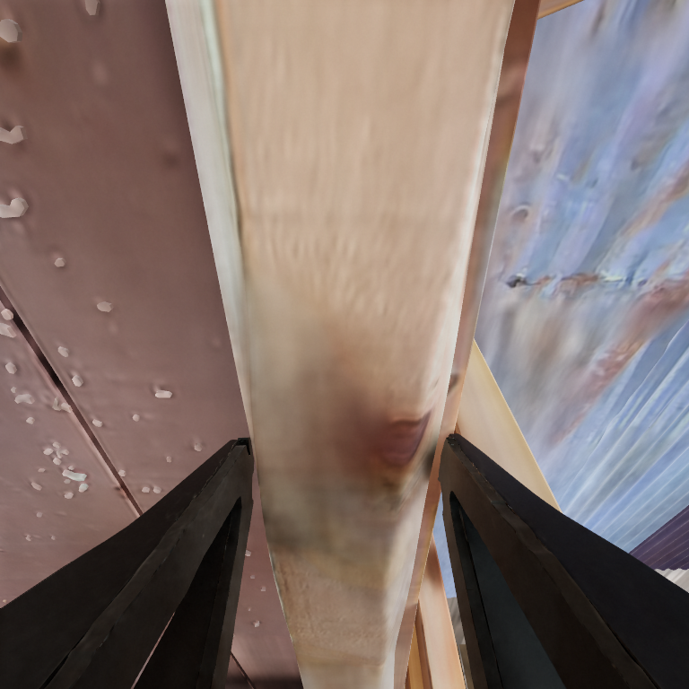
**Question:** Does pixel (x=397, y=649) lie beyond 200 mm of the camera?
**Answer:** Yes.

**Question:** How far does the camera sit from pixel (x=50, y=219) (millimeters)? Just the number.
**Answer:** 111

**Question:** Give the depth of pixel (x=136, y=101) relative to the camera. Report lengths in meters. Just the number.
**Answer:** 0.093

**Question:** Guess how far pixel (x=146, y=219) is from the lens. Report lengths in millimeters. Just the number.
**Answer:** 110

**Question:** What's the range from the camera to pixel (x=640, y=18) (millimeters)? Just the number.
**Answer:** 427

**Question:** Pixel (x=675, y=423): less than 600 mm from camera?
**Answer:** No.

